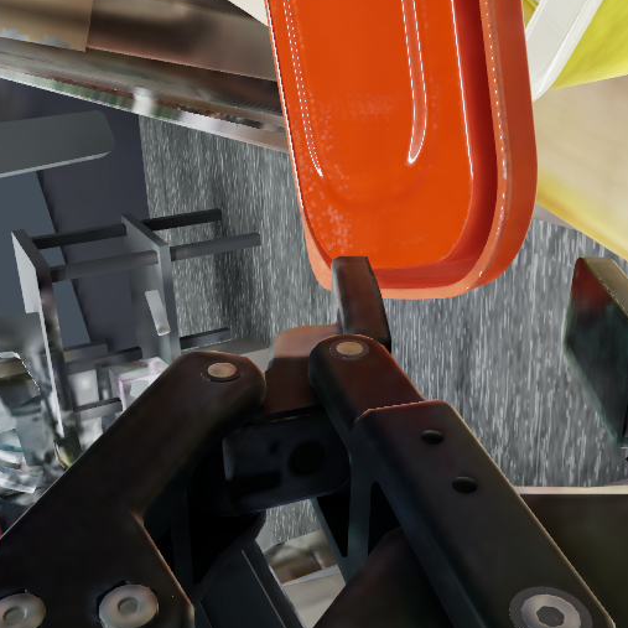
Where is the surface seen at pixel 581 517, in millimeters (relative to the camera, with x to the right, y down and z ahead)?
(30, 23, 94)

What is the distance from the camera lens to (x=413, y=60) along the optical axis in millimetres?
211

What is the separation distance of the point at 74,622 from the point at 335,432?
0.052 m

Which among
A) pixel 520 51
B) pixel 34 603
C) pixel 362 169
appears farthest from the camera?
pixel 362 169

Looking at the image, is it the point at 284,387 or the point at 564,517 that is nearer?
the point at 564,517

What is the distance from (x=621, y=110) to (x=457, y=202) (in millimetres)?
93

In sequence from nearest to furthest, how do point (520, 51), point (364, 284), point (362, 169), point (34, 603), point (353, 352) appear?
point (34, 603) < point (353, 352) < point (364, 284) < point (520, 51) < point (362, 169)

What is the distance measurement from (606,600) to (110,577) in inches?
1.89

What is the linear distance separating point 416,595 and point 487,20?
5.55 inches

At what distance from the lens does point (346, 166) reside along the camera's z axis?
0.253 meters

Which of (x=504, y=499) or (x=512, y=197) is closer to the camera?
(x=504, y=499)

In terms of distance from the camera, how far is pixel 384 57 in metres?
0.222

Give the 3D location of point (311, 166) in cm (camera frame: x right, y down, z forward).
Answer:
(-0.1, -4.8, 27.5)

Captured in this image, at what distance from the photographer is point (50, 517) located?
0.088m

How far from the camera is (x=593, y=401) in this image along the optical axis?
15.5cm

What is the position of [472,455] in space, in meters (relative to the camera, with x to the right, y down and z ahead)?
(0.017, 0.015, 0.092)

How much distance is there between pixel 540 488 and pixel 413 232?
134mm

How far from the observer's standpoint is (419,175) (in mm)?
220

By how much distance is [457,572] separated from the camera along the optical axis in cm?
7.7

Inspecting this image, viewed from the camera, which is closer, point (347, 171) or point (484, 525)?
point (484, 525)

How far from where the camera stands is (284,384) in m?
0.124

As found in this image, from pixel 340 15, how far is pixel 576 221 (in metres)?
0.112

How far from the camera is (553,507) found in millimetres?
96
